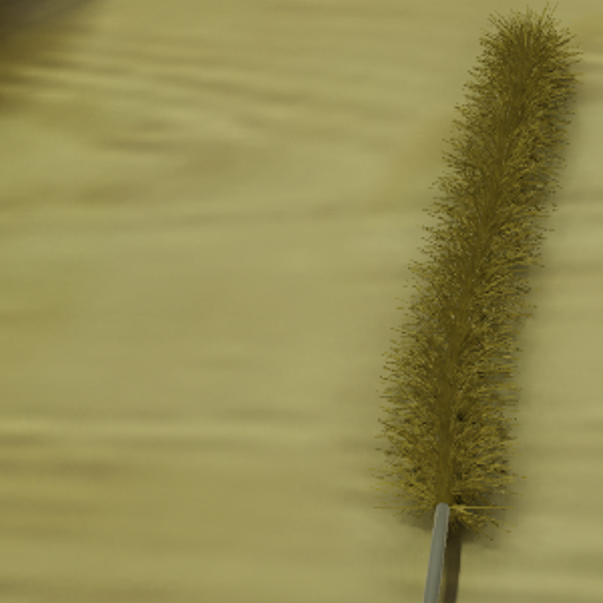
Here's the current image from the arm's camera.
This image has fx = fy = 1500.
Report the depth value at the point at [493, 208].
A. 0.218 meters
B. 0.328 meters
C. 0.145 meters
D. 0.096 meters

A

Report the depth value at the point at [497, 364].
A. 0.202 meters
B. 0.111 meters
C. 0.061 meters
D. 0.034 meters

A

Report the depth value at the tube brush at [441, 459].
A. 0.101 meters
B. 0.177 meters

B

